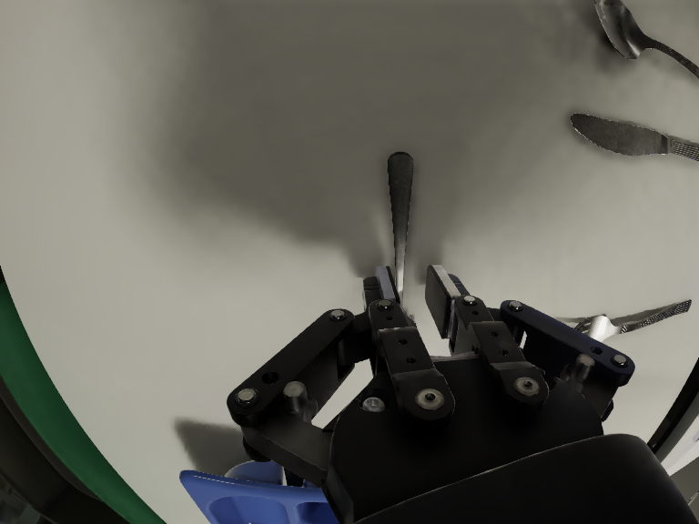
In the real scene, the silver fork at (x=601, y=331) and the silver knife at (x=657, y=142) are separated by 14 cm, point to point.
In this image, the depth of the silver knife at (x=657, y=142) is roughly 14 cm.
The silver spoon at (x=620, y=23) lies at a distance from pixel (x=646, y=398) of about 37 cm.
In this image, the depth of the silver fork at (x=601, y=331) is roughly 19 cm.
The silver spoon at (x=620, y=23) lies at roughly 11 cm from the camera.
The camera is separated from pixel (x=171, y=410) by 22 cm.
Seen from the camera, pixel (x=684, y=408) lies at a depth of 30 cm.
